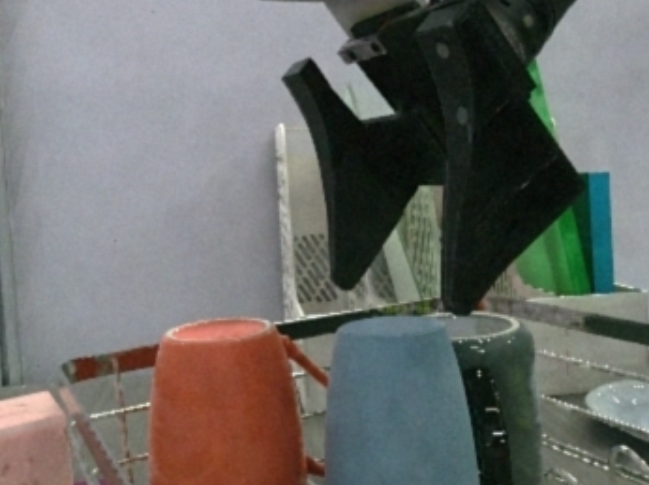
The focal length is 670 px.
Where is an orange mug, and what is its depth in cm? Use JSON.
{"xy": [227, 437], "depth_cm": 31.5}
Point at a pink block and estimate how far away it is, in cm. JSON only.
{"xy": [6, 480], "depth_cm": 34.6}
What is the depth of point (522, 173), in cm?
28.7
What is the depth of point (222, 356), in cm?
32.0
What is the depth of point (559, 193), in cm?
29.5
